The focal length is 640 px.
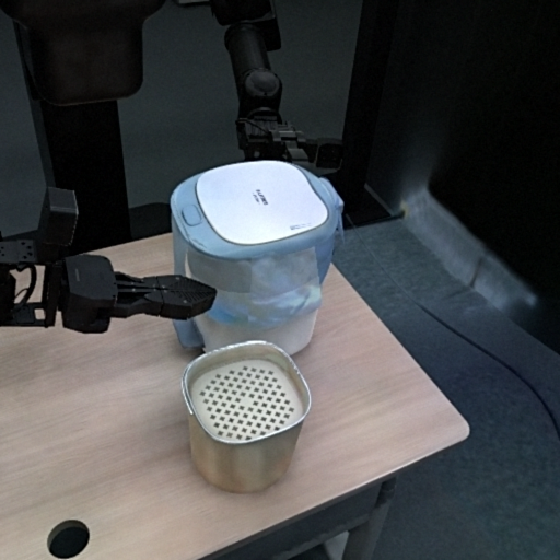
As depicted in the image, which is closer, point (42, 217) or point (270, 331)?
point (42, 217)

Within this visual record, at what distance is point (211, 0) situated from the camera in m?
1.27

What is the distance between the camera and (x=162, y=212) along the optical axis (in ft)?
6.02

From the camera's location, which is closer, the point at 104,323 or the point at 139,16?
the point at 104,323

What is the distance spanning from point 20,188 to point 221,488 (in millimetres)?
1939

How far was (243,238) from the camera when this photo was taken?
786 mm

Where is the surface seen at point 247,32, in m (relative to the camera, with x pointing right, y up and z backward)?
(-0.064, 0.491, -1.267)

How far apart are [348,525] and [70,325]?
70.0 cm

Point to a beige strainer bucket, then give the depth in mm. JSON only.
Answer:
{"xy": [243, 466], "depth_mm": 761}

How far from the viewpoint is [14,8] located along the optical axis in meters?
0.91

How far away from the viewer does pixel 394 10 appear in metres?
1.94

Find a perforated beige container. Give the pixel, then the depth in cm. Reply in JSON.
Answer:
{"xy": [212, 364], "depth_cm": 82.6}

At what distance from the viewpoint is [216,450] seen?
2.433ft

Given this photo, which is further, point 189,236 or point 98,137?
point 98,137

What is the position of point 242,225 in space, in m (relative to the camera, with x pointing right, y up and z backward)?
(-0.047, 0.068, -0.801)

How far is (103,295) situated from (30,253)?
0.09 meters

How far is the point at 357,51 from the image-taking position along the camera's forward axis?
2057mm

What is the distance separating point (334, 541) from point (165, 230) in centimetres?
91.4

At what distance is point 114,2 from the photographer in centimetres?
96.3
